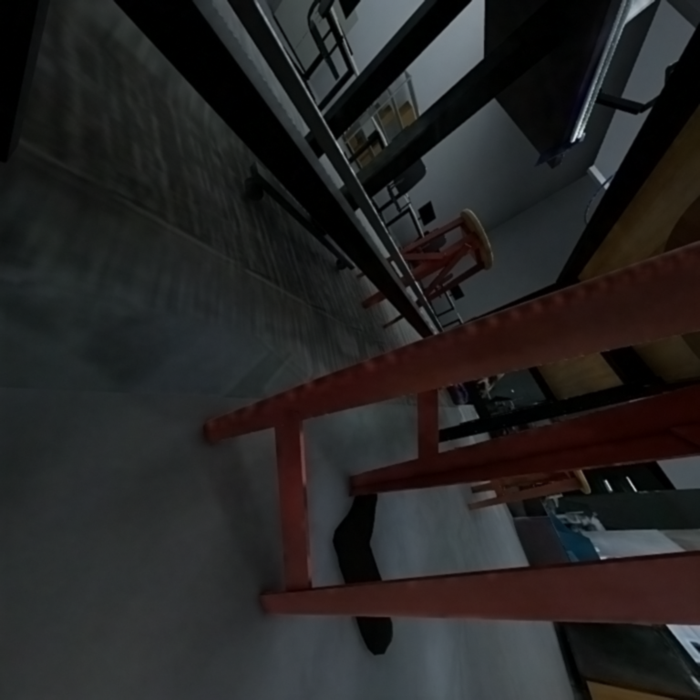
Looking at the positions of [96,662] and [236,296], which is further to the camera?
[236,296]

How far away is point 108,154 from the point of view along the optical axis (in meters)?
0.394

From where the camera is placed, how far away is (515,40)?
0.552 meters

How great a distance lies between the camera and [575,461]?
32.6 cm

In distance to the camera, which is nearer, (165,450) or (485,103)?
(165,450)

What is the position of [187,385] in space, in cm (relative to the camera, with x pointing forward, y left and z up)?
(34.7, 26.3, -5.7)

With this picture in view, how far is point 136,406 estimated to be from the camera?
28.7 cm

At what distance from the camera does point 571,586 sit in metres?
0.169

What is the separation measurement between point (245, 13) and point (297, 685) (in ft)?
2.774

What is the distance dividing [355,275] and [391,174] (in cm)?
67.4

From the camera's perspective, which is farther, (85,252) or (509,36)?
(509,36)

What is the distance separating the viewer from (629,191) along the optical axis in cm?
60.4

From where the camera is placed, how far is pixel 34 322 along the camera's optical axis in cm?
24.5

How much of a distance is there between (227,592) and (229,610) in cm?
1.8

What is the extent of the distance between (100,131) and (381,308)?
1428mm

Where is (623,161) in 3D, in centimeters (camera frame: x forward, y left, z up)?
(53.6, -68.4, 47.0)

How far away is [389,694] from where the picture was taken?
1.375 feet

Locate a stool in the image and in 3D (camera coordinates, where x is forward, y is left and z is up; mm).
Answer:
[475,234], at (1053, -615, 566)
